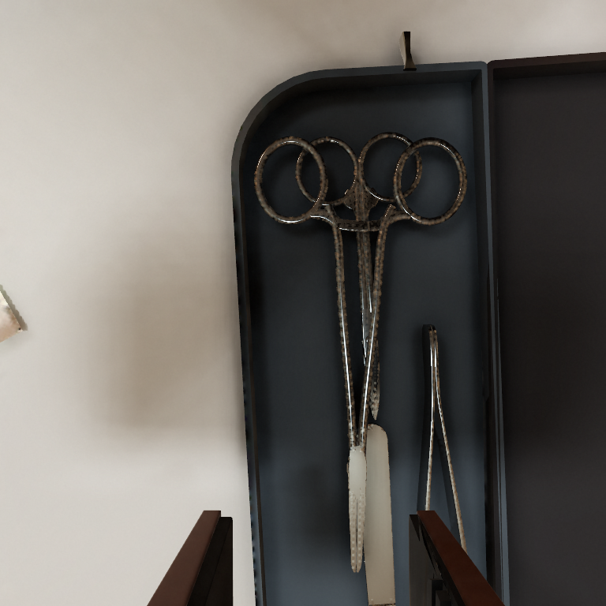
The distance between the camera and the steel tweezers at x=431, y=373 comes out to 14.3 cm.
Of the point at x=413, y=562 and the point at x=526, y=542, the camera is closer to the point at x=413, y=562.
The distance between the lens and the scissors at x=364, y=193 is 14.6 cm.
